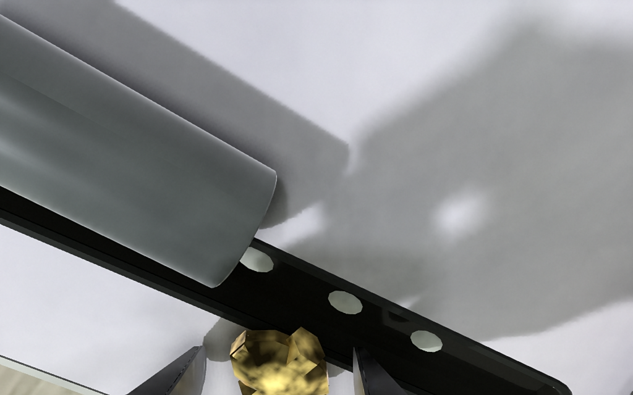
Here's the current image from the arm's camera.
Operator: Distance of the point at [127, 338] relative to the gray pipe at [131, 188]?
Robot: 2.2 in
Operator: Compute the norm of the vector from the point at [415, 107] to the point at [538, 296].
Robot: 2.0 in
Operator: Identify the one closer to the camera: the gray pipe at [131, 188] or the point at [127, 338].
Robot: the gray pipe at [131, 188]
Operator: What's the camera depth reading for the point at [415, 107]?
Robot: 3.7 in
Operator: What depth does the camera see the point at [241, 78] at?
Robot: 3.6 in
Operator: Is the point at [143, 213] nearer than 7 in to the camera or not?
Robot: yes
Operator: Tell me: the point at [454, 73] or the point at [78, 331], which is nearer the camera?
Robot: the point at [454, 73]
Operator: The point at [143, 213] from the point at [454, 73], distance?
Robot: 2.1 in
